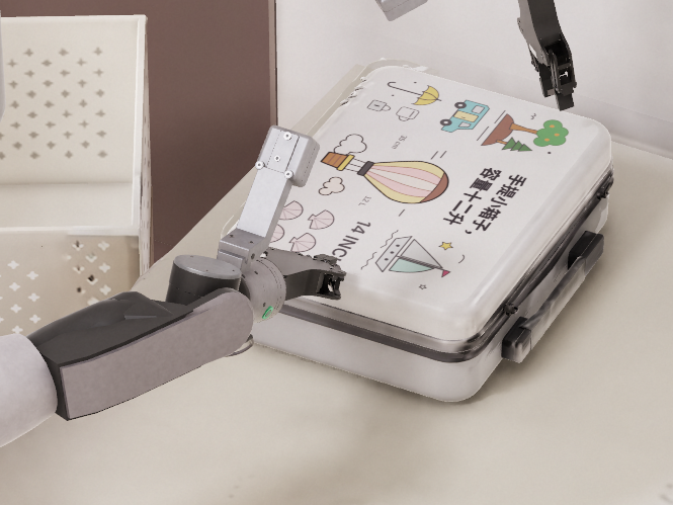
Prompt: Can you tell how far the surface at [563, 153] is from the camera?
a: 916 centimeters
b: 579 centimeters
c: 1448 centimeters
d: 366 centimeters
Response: d

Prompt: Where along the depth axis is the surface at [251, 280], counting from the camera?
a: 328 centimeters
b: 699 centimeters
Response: a

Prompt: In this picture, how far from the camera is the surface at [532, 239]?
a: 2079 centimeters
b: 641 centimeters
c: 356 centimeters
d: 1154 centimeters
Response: c

